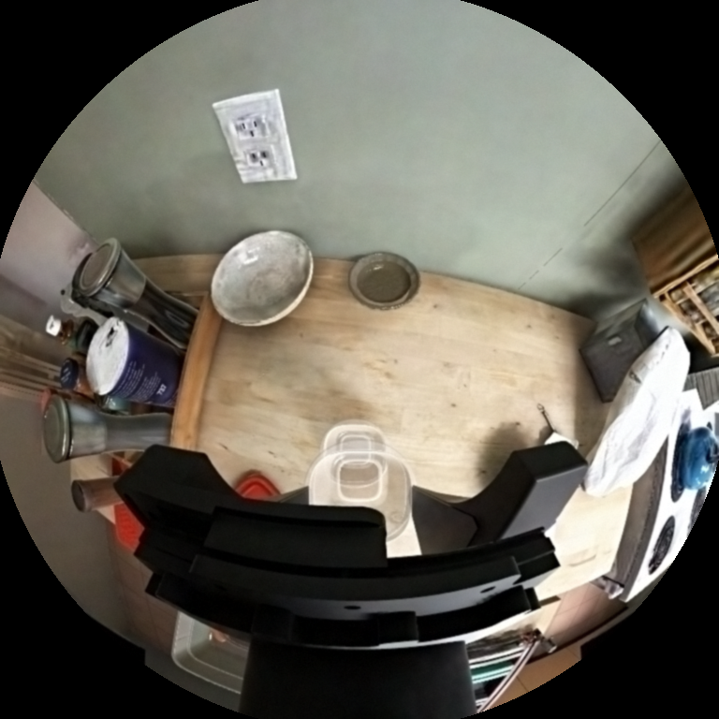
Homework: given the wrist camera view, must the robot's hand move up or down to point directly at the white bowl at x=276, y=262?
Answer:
up
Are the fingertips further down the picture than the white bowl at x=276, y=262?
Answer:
yes
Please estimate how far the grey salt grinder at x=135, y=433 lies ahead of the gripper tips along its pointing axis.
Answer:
57 mm
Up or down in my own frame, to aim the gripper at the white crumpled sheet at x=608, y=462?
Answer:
down
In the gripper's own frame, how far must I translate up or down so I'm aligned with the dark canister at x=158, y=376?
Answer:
up by 29 mm
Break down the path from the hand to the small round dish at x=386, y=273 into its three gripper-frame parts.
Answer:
right by 39 mm, up by 116 mm, forward by 269 mm
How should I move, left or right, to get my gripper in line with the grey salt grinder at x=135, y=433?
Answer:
left
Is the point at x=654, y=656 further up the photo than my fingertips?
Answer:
no
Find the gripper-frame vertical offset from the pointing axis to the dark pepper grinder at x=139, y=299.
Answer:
up by 118 mm
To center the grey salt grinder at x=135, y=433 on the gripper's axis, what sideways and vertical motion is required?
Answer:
left by 259 mm, down by 25 mm
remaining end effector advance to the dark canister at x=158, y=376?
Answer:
101 mm
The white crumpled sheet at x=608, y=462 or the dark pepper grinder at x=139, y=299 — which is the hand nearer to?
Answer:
the dark pepper grinder
